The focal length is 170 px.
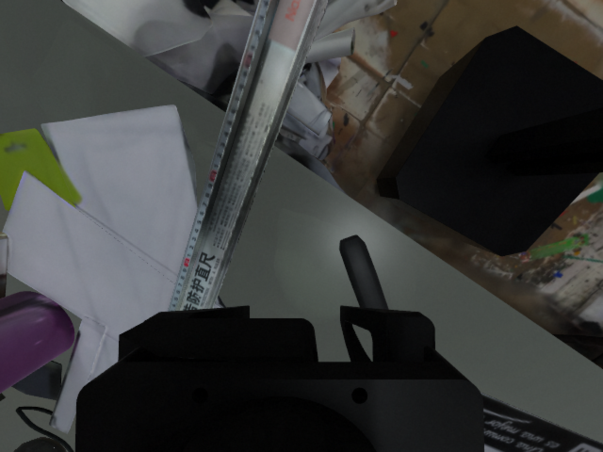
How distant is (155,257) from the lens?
7.73 inches

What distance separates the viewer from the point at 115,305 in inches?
8.48

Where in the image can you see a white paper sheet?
(50,226)

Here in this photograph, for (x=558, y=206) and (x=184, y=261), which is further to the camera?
(x=558, y=206)

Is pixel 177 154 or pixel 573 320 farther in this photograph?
pixel 573 320

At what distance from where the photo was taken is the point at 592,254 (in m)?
0.916

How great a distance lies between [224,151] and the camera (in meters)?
0.155

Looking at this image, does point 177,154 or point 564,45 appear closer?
point 177,154

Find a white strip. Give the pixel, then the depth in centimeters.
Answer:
(82,342), 23.0 centimeters

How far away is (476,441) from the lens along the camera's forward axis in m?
0.043

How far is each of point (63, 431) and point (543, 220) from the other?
1.385 m

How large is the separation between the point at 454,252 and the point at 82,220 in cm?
134.4

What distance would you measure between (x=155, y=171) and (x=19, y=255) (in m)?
0.215

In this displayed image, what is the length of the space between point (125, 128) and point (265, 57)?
0.147m

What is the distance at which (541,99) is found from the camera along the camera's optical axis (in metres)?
0.575

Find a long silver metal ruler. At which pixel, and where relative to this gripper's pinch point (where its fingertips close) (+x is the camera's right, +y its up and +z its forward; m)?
(268, 57), offset (-0.021, 0.212, -0.001)

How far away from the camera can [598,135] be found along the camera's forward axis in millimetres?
374

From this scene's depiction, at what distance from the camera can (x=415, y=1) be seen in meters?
0.735

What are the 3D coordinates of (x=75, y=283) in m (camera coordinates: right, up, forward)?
(-0.275, -0.071, 0.212)

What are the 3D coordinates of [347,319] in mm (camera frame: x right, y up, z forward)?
(32, -66, 123)
